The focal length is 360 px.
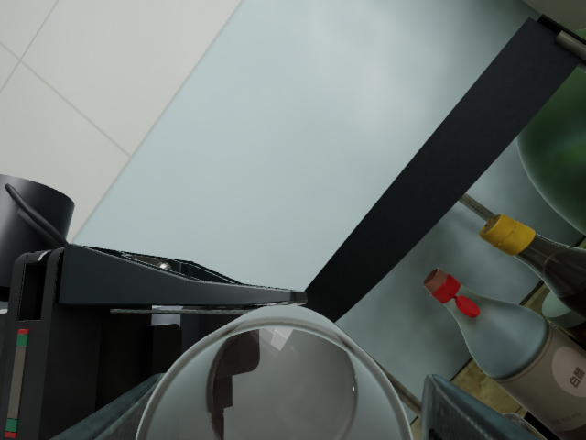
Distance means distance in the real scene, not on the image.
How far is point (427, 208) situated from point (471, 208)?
24.7 centimetres

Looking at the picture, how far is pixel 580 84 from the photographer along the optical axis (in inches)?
11.80

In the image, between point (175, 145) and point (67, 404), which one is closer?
point (67, 404)

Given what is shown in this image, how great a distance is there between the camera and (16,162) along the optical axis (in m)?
0.678

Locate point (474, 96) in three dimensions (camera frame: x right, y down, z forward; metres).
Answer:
(0.129, -0.088, 0.258)

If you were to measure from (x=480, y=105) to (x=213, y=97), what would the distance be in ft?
1.473

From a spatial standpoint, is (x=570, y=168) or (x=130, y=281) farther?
(x=570, y=168)

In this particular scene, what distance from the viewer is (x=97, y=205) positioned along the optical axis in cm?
64.3

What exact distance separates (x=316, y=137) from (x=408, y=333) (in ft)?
1.070

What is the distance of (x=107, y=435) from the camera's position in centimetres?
6.1

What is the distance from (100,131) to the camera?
0.643m

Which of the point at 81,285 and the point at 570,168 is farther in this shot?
the point at 570,168

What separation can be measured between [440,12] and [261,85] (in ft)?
0.938

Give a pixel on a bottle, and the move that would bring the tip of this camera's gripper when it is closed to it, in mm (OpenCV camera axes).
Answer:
[528,338], offset (227, 70, 259)

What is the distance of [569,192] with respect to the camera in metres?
0.340

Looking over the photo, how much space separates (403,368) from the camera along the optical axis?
0.539 m

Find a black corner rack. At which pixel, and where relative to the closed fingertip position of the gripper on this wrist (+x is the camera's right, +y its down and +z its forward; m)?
(421,181), offset (0.098, -0.075, 0.186)

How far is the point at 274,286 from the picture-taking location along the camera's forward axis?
1.899ft

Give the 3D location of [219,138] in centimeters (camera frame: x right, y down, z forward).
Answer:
(-12.2, -13.4, 59.8)
